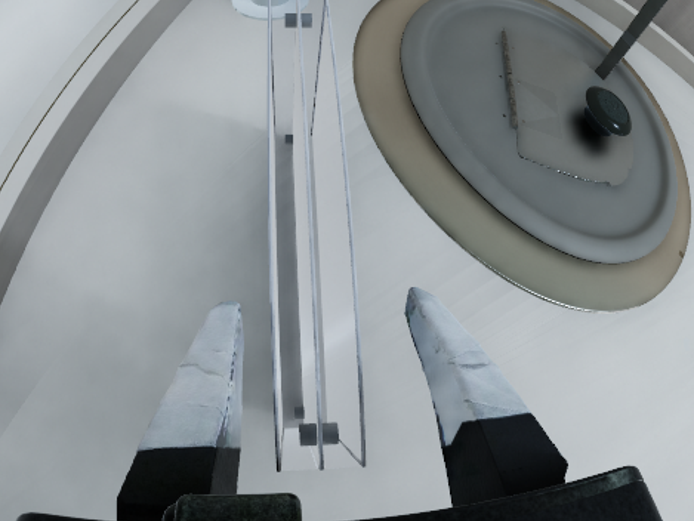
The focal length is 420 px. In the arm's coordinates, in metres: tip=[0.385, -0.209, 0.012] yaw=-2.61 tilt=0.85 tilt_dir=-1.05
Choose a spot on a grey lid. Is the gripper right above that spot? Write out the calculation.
Grey lid: pixel (465, 54)
Spot straight below the gripper: (307, 337)
Gap right in the picture ≈ 0.120 m
Gap up in the picture ≈ 0.193 m
Picture right, in the arm's axes = (cos(yaw), sin(yaw)) = (cos(-2.61), sin(-2.61)) = (-0.862, -0.507)
Picture up, in the arm's axes = (-sin(yaw), cos(yaw)) = (0.507, -0.862)
Move = gap right × picture right + gap up × picture up = 0.120 × (-0.862, -0.507) + 0.193 × (0.507, -0.862) = (-0.006, -0.227) m
New position = tip + move = (0.385, -0.209) + (-0.006, -0.227) = (0.379, -0.436) m
Length of the move = √((-0.006)² + (-0.227)²) = 0.227 m
Lined up (within 0.02 m)? 0.227 ≥ 0.02, so no
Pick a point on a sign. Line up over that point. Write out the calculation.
Sign: pixel (296, 138)
Spot straight below the gripper: (307, 337)
Gap right in the picture ≈ -0.006 m
Gap up in the picture ≈ 0.045 m
Picture right, in the arm's axes = (cos(yaw), sin(yaw)) = (cos(-2.61), sin(-2.61)) = (-0.862, -0.507)
Picture up, in the arm's axes = (-sin(yaw), cos(yaw)) = (0.507, -0.862)
Move = gap right × picture right + gap up × picture up = -0.006 × (-0.862, -0.507) + 0.045 × (0.507, -0.862) = (0.028, -0.036) m
New position = tip + move = (0.385, -0.209) + (0.028, -0.036) = (0.413, -0.245) m
Length of the move = √(0.028² + (-0.036)²) = 0.046 m
Lined up before the move (within 0.02 m)? 0.046 ≥ 0.02, so no
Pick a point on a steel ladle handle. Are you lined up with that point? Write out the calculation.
Steel ladle handle: pixel (619, 48)
Spot straight below the gripper: (307, 337)
Gap right in the picture ≈ 0.260 m
Gap up in the picture ≈ 0.216 m
Picture right, in the arm's axes = (cos(yaw), sin(yaw)) = (cos(-2.61), sin(-2.61)) = (-0.862, -0.507)
Picture up, in the arm's axes = (-sin(yaw), cos(yaw)) = (0.507, -0.862)
Move = gap right × picture right + gap up × picture up = 0.260 × (-0.862, -0.507) + 0.216 × (0.507, -0.862) = (-0.115, -0.318) m
New position = tip + move = (0.385, -0.209) + (-0.115, -0.318) = (0.270, -0.527) m
Length of the move = √((-0.115)² + (-0.318)²) = 0.338 m
Lined up (within 0.02 m)? 0.338 ≥ 0.02, so no
